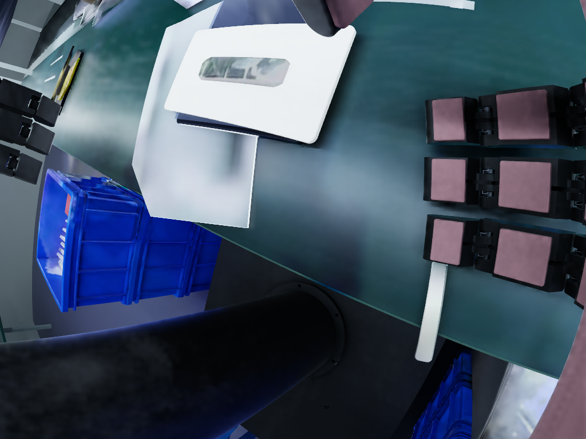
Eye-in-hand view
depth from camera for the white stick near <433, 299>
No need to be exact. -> about 0.17 m
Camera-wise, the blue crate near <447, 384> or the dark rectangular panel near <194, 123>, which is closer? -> the dark rectangular panel
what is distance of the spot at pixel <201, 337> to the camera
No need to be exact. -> about 0.31 m
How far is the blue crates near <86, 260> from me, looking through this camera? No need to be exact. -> about 0.71 m
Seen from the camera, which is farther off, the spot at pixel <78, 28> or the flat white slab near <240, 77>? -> the spot at pixel <78, 28>
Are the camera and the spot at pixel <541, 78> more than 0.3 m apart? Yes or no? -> no
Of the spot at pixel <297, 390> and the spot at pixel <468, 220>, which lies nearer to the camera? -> the spot at pixel <468, 220>
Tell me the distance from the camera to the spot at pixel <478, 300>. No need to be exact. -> about 0.16 m
